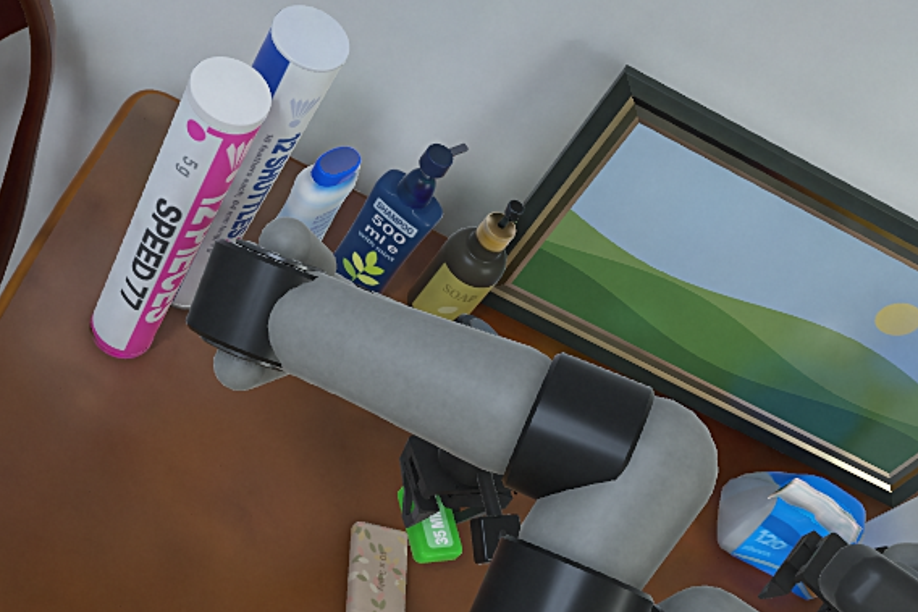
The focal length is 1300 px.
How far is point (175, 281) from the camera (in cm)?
122.4
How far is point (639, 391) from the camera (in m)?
0.753
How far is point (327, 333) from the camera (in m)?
0.795
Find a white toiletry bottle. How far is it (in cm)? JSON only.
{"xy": [306, 201], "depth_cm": 129.2}
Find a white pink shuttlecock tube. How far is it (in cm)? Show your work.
Position in the image: (143, 264)
Opposite edges: (132, 216), (200, 246)
Span in pixels = √((200 - 132)² + (246 - 216)²) = 74 px
Physical span ≈ 6.6 cm
Distance from the camera = focal length · physical span / span in pixels = 1300 · 6.6 / 74 = 115.9 cm
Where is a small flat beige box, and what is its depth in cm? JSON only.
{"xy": [380, 556], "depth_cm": 131.6}
